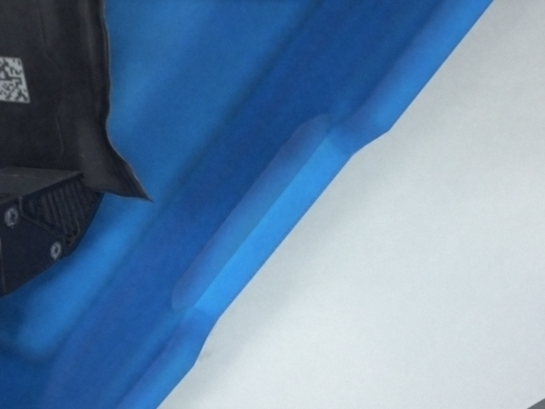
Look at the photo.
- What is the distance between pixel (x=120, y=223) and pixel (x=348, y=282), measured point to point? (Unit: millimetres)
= 109
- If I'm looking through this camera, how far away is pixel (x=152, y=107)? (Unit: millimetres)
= 202
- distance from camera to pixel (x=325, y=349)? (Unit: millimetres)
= 250
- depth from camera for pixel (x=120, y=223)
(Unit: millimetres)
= 217
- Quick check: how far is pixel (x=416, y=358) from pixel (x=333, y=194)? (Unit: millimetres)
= 102
